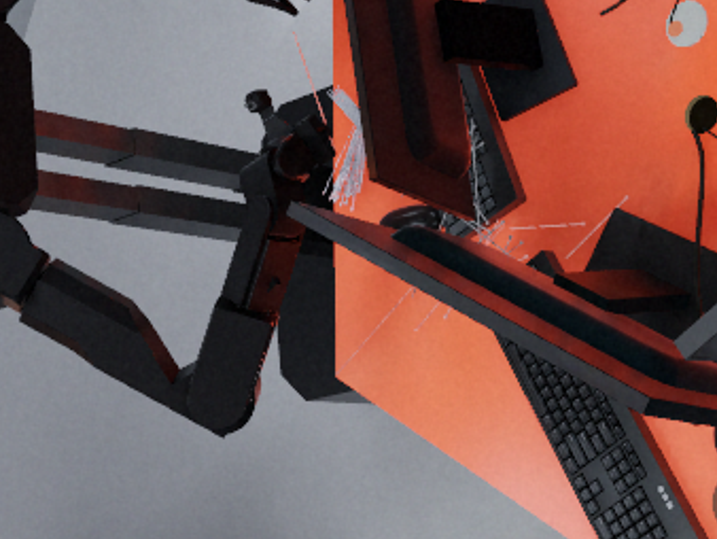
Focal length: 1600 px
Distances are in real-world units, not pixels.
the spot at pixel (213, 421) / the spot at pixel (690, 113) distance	2.5 ft
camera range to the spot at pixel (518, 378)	7.1 ft
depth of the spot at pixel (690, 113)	6.8 ft
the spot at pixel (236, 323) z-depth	7.0 ft
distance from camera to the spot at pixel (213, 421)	7.1 ft
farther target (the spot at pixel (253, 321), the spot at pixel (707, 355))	The spot at pixel (253, 321)
